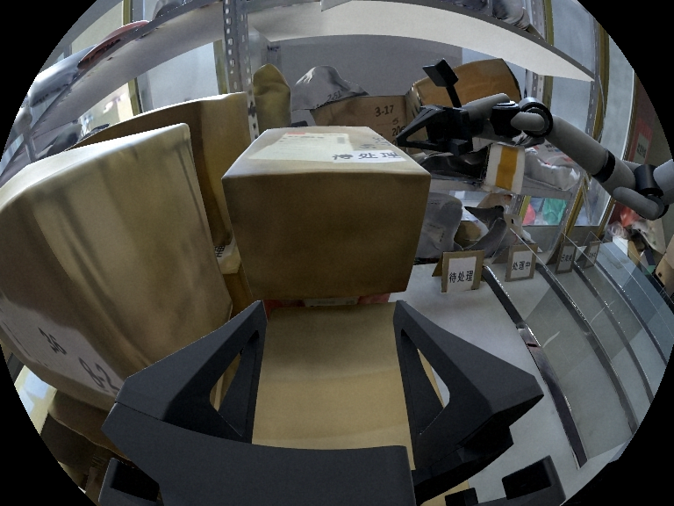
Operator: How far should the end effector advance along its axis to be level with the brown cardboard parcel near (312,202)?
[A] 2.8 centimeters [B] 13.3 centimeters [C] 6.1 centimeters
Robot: C
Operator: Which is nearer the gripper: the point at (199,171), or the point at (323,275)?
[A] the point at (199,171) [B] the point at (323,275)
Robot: B
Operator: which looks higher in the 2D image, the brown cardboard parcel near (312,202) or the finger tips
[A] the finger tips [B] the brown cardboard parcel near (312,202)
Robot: B
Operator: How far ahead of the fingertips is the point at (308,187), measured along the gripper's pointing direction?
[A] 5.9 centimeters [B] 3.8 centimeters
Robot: A
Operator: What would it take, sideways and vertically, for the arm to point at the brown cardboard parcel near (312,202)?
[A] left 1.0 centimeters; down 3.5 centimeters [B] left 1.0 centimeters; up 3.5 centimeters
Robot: B
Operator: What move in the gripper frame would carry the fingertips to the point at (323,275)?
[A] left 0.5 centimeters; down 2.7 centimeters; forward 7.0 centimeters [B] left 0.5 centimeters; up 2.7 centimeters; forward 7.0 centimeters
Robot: A
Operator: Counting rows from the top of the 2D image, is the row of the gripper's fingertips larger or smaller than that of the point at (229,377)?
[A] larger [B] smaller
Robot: B
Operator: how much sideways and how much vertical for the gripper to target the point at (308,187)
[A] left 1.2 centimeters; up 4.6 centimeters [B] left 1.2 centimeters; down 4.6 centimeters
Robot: A
